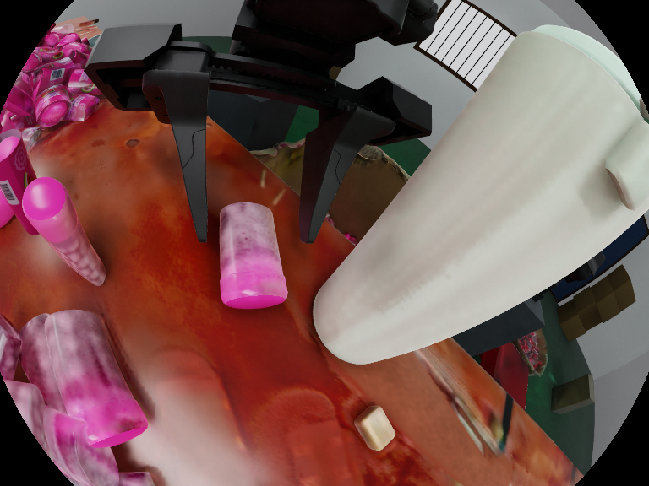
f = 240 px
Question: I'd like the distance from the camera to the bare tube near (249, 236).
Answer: about 13.1cm

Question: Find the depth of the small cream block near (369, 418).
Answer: about 10.9cm

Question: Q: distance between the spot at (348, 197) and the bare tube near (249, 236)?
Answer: about 51.6cm

